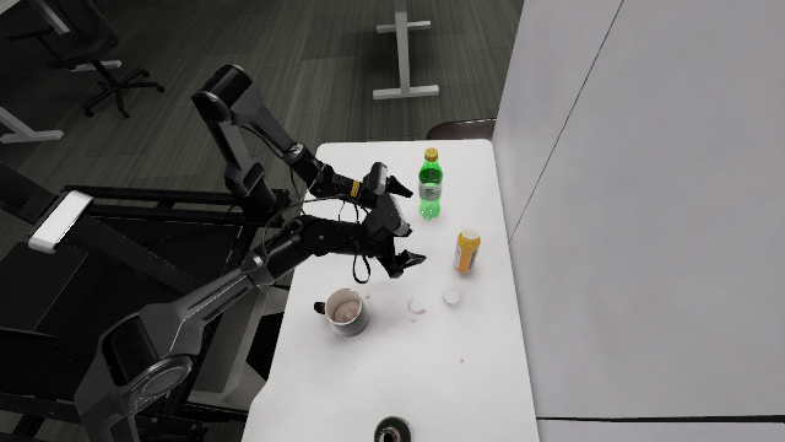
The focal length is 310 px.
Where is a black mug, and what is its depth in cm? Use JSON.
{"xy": [355, 321], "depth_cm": 67.5}
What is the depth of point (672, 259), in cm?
28.1
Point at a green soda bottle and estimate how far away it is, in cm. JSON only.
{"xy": [433, 187], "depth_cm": 76.4}
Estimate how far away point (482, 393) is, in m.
0.655
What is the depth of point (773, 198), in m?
0.199
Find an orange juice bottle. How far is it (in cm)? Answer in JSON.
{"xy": [463, 263], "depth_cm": 75.3}
